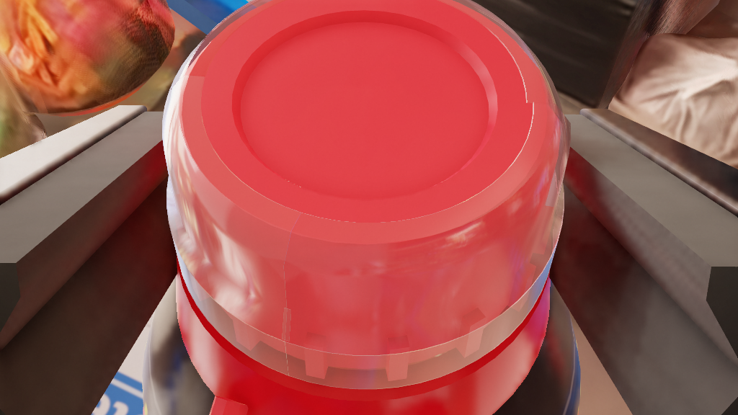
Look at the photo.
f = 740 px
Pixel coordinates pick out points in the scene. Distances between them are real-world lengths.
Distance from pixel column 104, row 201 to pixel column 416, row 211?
Estimated: 31 mm.

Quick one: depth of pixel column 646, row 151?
That's 87 mm.

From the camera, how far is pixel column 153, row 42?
About 530 mm from the camera.

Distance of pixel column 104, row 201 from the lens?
Maybe 72 mm.

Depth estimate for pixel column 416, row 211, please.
It's about 75 mm away.

